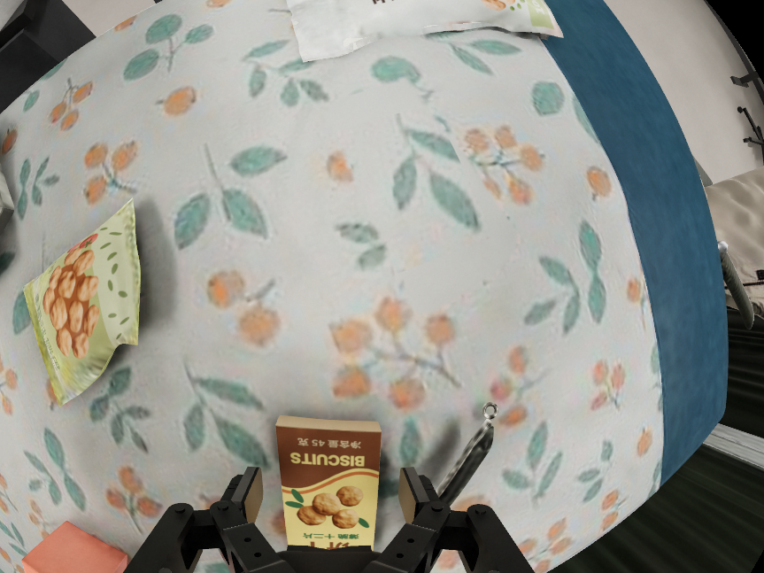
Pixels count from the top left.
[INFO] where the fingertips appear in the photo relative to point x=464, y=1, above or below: below
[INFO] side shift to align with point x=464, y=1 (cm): right by 9.6
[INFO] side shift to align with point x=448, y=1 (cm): right by 8.3
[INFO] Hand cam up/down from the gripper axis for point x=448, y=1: up
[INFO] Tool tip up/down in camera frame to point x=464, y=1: up
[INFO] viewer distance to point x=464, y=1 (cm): 15.4
